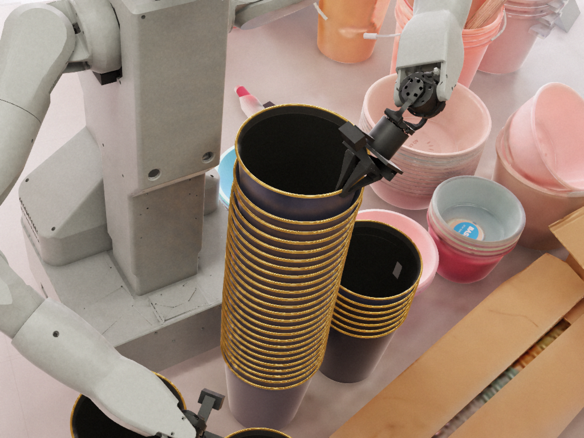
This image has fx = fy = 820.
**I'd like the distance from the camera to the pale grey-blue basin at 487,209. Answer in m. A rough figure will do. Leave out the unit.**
2.5

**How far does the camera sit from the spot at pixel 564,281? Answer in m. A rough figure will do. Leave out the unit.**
2.3

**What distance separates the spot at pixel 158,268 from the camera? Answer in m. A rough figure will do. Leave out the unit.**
2.0

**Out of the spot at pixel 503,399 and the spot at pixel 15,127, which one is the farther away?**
spot at pixel 503,399

